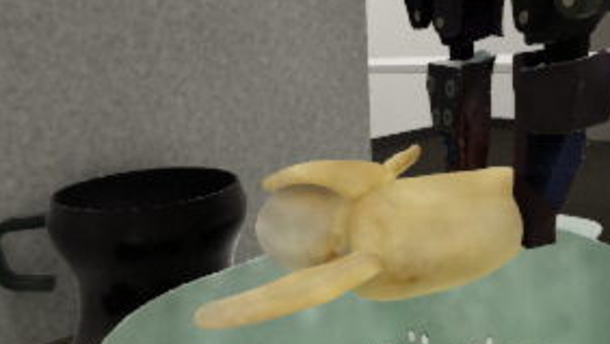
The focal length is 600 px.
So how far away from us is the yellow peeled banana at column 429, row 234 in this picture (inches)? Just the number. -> 7.7
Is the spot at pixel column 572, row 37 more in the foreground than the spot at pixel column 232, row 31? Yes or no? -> Yes.
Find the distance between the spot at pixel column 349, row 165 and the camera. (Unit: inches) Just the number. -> 8.4
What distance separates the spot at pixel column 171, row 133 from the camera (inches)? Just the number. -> 19.7
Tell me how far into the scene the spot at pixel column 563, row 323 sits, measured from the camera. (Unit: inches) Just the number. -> 12.9
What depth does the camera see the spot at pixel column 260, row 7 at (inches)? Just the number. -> 21.5
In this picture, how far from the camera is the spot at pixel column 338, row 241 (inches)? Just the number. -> 7.9
